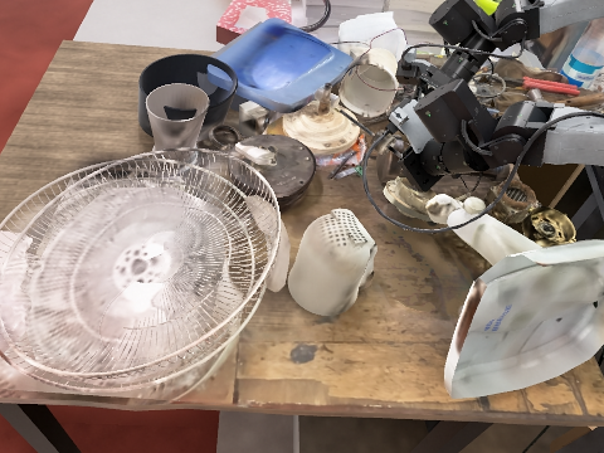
> I need to know: is the clear water bottle located at column 581, row 58 nearer the camera than the white fan motor cover located at column 339, row 252 is?
No
> If I'm looking through this camera, how far away is the fan guard grille located at column 173, row 253 (cm)?
About 82.1 cm
> Determine whether pixel column 342, row 308 is positioned at a distance of less than 200 cm from the camera.
Yes
